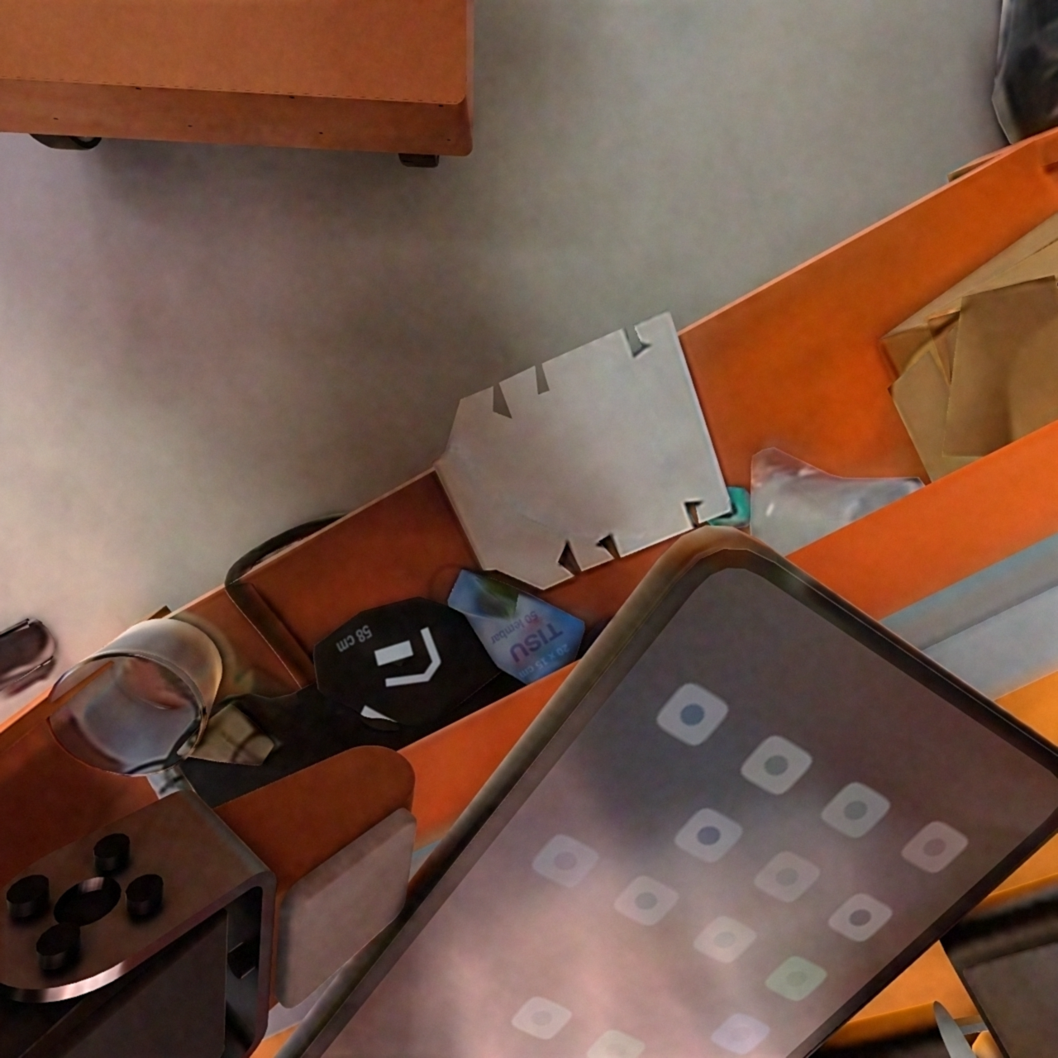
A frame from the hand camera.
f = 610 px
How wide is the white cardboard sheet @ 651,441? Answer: Probably around 35.4 cm.
